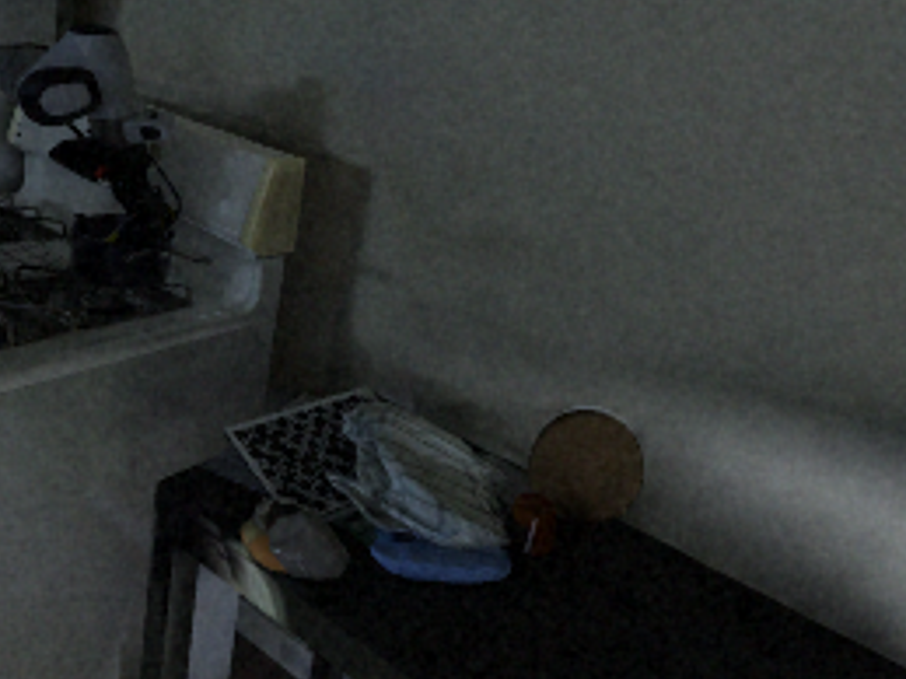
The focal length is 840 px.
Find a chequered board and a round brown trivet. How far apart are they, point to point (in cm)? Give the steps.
Chequered board: at (313, 449), depth: about 132.9 cm
Round brown trivet: at (592, 481), depth: about 133.9 cm
Offset in the image plane: about 44.7 cm
Depth offset = 133.9 - 132.9 = 1.0 cm
Total distance = sqrt(offset in the image plane^2 + depth offset^2) = sqrt(44.7^2 + 1.0^2) = 44.7 cm
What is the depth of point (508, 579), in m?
1.181
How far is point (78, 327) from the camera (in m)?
1.312
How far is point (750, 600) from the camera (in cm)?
123.5
